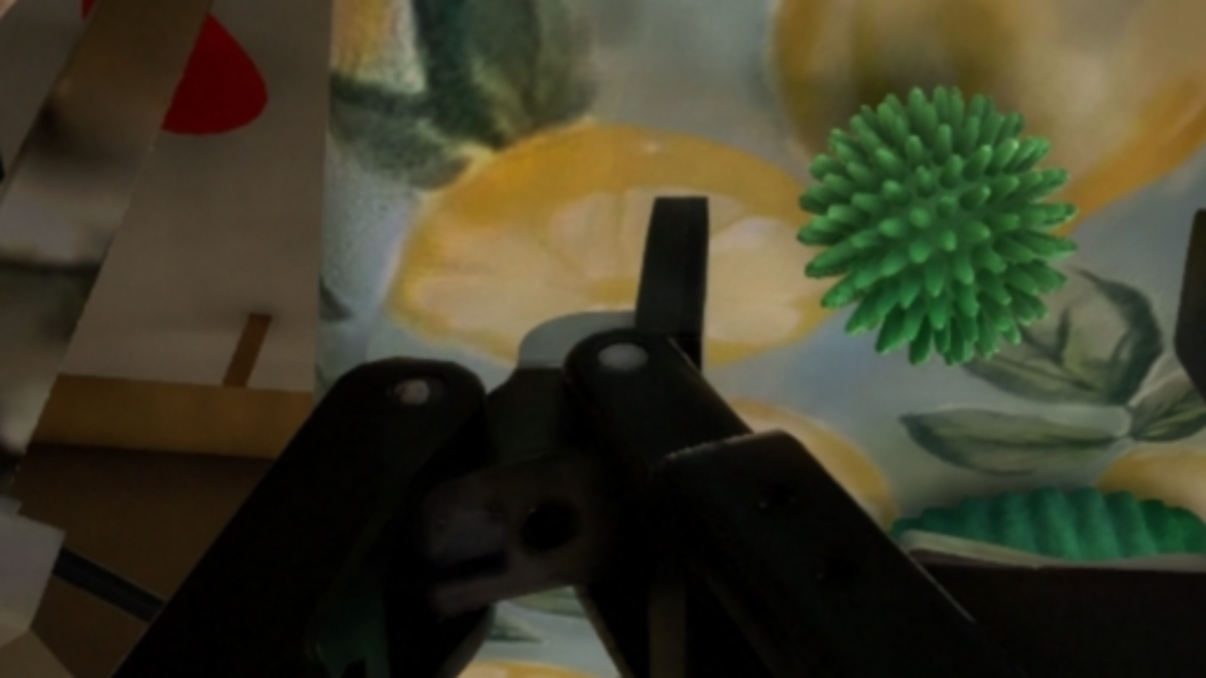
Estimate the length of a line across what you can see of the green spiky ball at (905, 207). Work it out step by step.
True span ≈ 3.9 cm
Endpoints: (817, 157), (1053, 292)
Apparent span = √((1053 - 817)² + (292 - 157)²) = 272 px
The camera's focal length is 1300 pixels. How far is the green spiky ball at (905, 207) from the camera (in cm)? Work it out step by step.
Distance = focal length × true span / apparent span = 1300 × 3.9 / 272 = 18.6 cm
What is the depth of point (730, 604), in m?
0.090
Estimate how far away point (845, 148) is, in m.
0.176
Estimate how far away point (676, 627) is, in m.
0.100
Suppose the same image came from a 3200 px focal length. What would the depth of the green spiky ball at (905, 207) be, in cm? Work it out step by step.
Distance = focal length × true span / apparent span = 3200 × 3.9 / 272 = 45.9 cm
